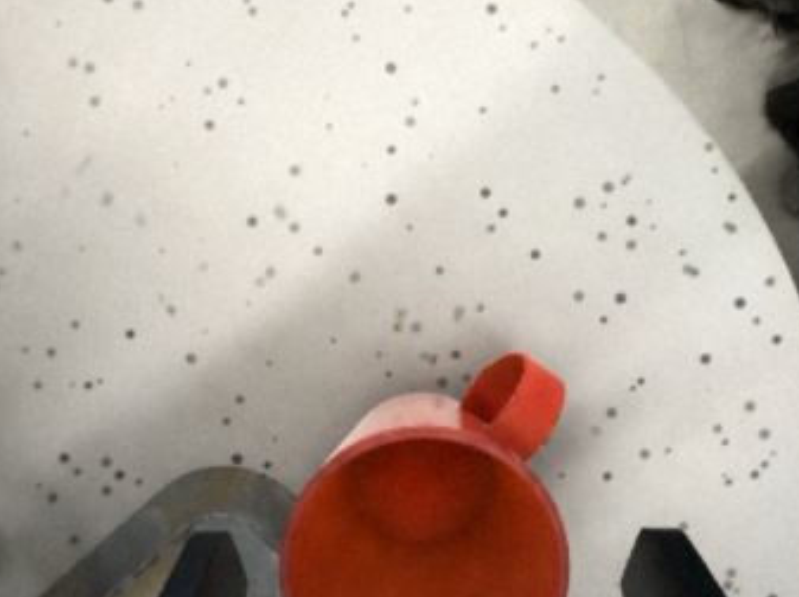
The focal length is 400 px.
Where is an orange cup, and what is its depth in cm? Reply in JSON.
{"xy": [380, 520], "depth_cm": 11.8}
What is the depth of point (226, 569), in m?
0.08
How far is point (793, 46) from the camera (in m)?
0.67
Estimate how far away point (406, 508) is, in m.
0.12
